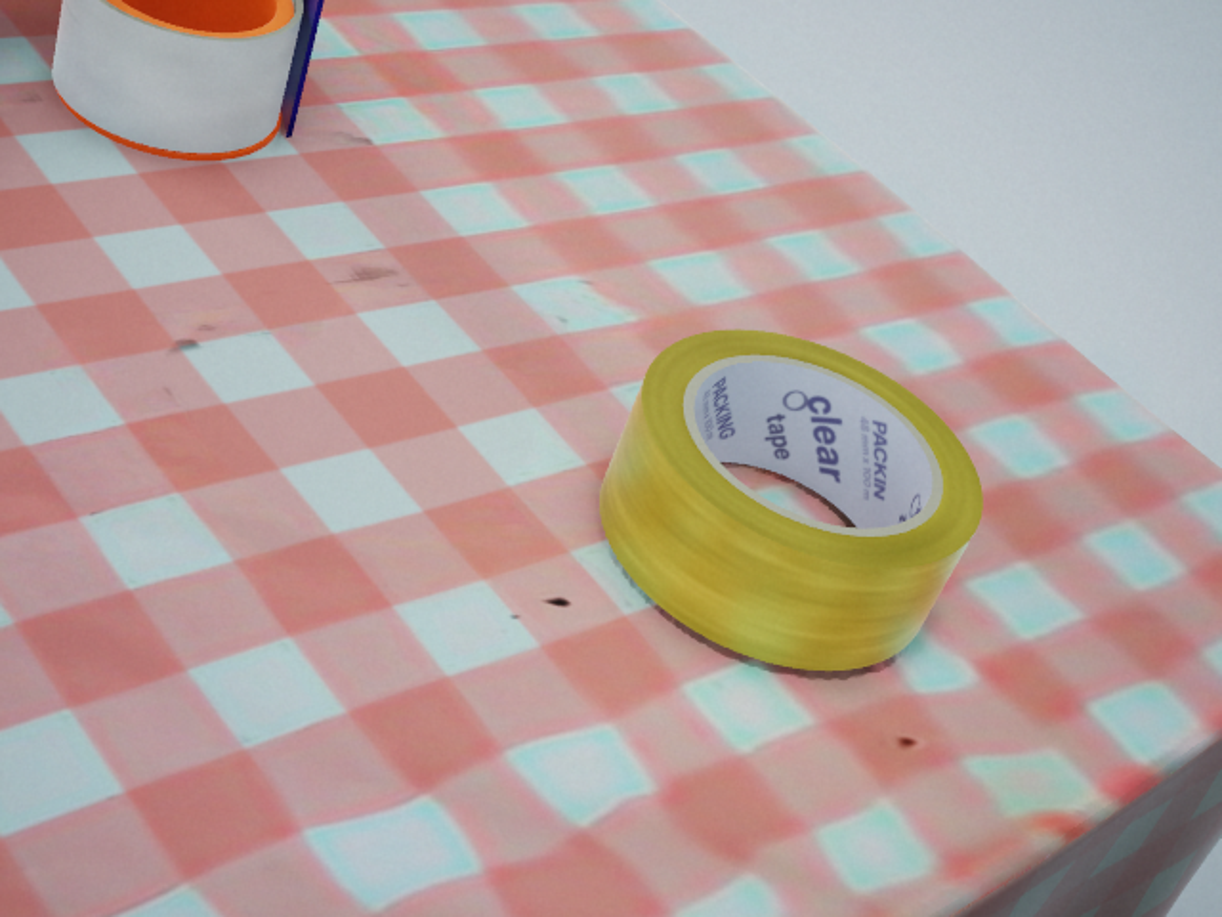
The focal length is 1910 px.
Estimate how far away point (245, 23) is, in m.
0.70
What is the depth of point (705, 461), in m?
0.55
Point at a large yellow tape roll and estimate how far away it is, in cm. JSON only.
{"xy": [835, 598], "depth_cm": 54.1}
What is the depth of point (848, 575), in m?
0.54
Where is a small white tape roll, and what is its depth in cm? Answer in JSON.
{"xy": [203, 75], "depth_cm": 64.3}
